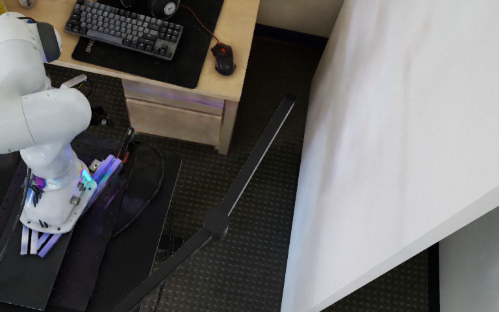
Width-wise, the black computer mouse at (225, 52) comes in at 0.06m.
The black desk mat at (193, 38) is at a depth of 1.69m.
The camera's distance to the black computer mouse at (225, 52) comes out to 1.64m.
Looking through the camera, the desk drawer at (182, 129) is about 2.20m away.
